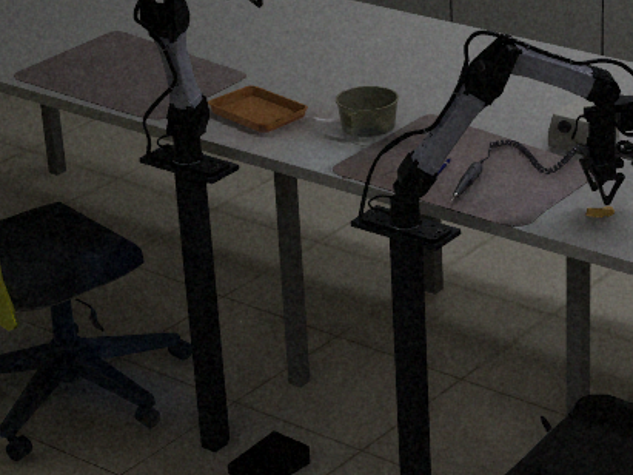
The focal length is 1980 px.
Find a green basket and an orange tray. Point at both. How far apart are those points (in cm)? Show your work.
Green basket: at (371, 114), depth ≈ 464.0 cm
Orange tray: at (271, 110), depth ≈ 482.8 cm
Offset across the image ≈ 25.0 cm
Depth offset = 482.8 − 464.0 = 18.8 cm
Distance = √(offset across the image² + depth offset²) = √(25.0² + 18.8²) = 31.3 cm
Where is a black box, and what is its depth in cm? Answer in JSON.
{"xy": [276, 466], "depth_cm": 473.0}
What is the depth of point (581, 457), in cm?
396.6
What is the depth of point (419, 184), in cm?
412.5
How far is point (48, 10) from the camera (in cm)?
553.4
